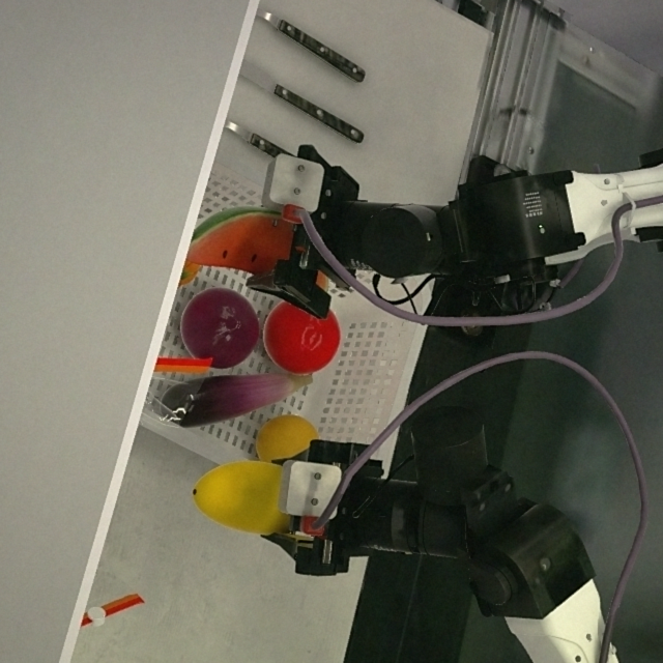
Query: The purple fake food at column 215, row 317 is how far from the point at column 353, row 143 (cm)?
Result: About 30 centimetres
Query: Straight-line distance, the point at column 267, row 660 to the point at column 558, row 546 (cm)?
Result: About 50 centimetres
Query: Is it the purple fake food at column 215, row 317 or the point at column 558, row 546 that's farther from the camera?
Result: The purple fake food at column 215, row 317
